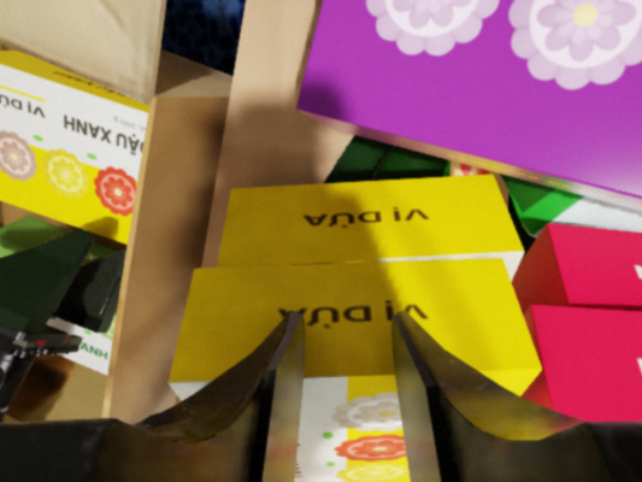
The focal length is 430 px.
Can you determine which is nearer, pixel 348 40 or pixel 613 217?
pixel 348 40

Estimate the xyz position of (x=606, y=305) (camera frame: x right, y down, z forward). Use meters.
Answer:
(0.127, 0.029, 0.187)

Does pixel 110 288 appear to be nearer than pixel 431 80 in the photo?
No

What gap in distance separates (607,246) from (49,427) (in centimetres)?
23.7

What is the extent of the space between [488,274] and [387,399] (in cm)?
6.6

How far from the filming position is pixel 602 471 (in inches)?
1.24

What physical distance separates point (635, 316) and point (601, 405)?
4.6cm

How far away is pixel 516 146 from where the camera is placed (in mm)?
150

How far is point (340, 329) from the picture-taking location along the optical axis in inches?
6.50

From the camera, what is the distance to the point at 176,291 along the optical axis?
0.988 ft

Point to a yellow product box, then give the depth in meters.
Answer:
(312,224), 0.201 meters

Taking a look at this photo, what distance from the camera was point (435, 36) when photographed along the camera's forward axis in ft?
0.504

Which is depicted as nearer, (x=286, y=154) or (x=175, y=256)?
(x=286, y=154)

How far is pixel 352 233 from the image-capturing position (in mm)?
196

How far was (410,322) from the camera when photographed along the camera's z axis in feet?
0.422

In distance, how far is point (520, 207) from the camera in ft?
0.780

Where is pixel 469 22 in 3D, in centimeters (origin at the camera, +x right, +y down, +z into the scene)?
(5.2, -7.7, 15.0)

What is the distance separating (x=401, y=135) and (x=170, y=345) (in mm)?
258
